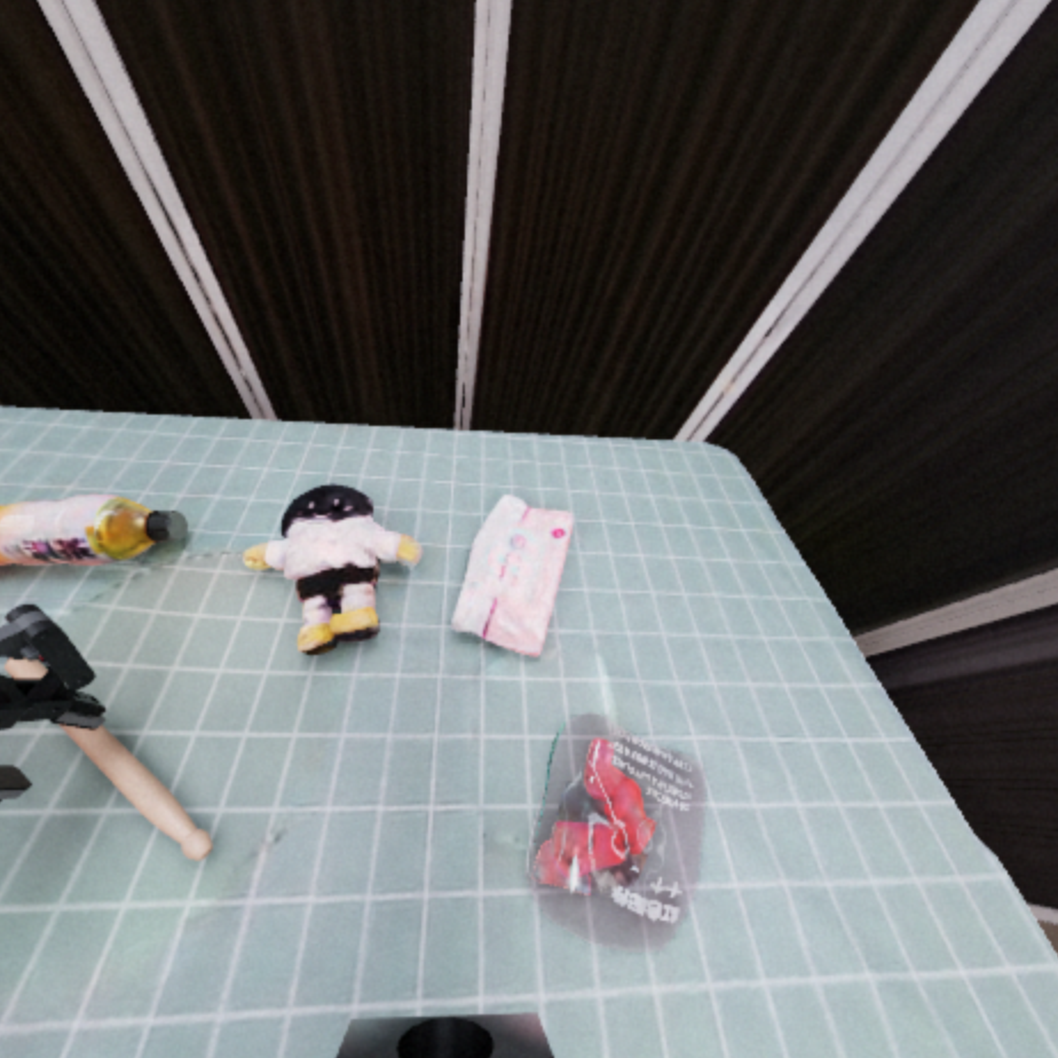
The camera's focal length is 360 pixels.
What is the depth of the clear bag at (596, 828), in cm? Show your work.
True span ~ 12.9 cm
Endpoints: (536, 814), (700, 854)
Span in pixels = sqrt((700 - 536)**2 + (854 - 814)**2) = 169 px
Depth = focal length * true span / span in pixels = 360 * 12.9 / 169 = 27.5 cm
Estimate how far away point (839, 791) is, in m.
0.313
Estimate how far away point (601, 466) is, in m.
0.515
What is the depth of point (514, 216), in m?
0.622
